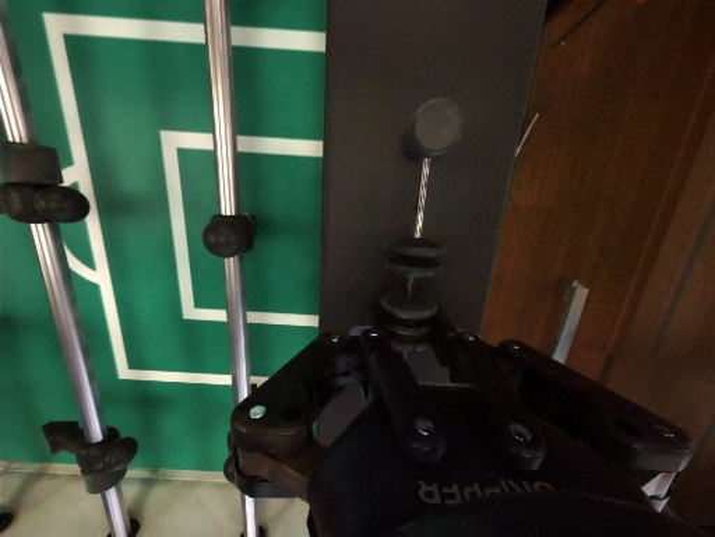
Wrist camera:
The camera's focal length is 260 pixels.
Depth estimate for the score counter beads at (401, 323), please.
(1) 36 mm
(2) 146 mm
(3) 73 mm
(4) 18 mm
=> (2) 146 mm
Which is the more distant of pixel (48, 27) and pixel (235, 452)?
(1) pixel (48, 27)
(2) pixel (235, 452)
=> (1) pixel (48, 27)
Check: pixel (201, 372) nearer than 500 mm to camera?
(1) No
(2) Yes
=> (2) Yes
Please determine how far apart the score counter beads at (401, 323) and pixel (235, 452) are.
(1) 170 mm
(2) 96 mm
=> (2) 96 mm
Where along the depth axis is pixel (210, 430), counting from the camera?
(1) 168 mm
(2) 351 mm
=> (2) 351 mm
